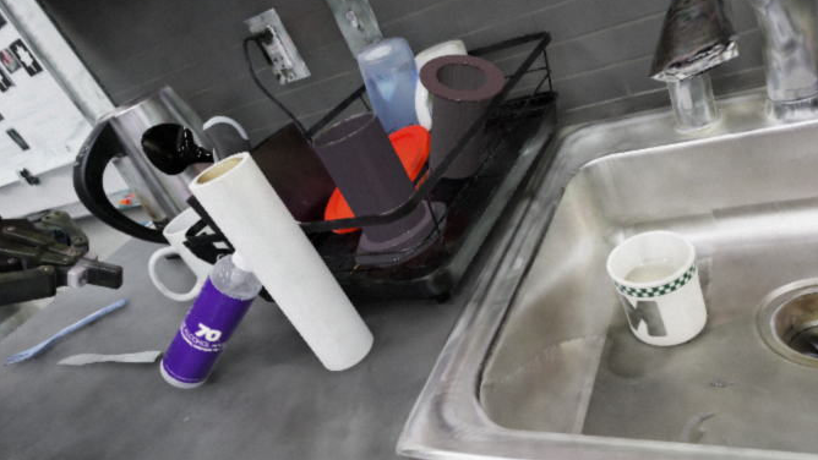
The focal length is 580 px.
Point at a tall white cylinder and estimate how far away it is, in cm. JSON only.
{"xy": [251, 197], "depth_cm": 44.2}
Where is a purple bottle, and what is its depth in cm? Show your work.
Position in the image: (214, 323)
Edge pixels: (188, 310), (232, 337)
Apparent size = sqrt((232 - 188)**2 + (337 - 310)**2) = 52 px
Physical size ~ 4.8 cm
Distance = focal length * physical size / apparent size = 580 * 4.8 / 52 = 53.5 cm
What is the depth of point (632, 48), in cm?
73.7
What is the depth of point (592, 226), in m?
0.70
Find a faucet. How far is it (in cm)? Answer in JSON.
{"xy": [806, 107], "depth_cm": 55.9}
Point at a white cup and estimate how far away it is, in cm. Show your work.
Position in the image: (655, 307)
Edge pixels: (645, 232), (667, 346)
Apparent size = sqrt((667 - 645)**2 + (346 - 232)**2) = 116 px
Physical size ~ 11.3 cm
Distance = focal length * physical size / apparent size = 580 * 11.3 / 116 = 56.5 cm
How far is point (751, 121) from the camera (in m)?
0.60
